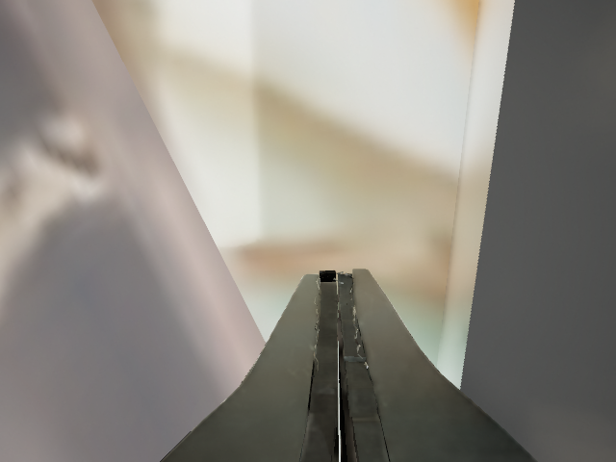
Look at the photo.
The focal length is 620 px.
How far away does the spot at pixel (585, 312) sit from the point where this was shot? Round it. Reply in plain English. Answer: The spot at pixel (585, 312) is at a depth of 0.07 meters.
Estimate the camera's range to the spot at pixel (424, 366). Round it. Reply in plain English. Answer: Measured from the camera, the spot at pixel (424, 366) is 0.07 meters away.
Depth estimate for the spot at pixel (501, 24), please. Round it. Reply in plain English. Answer: The spot at pixel (501, 24) has a depth from the camera of 0.06 meters.
Let me know the depth of the spot at pixel (484, 75). Round it. Reply in plain English. Answer: The spot at pixel (484, 75) sits 0.08 meters from the camera.
Please report the distance between the lens and the spot at pixel (485, 27). Round it. Reply in plain English. Answer: The z-distance from the camera to the spot at pixel (485, 27) is 0.08 meters.
what is distance of the spot at pixel (599, 400) to the camera
Round it. Reply in plain English. Answer: The spot at pixel (599, 400) is at a depth of 0.07 meters.
How far is the spot at pixel (492, 195) from where the picture was taken? Round it. Reply in plain English. Answer: Seen from the camera, the spot at pixel (492, 195) lies at a depth of 0.06 meters.
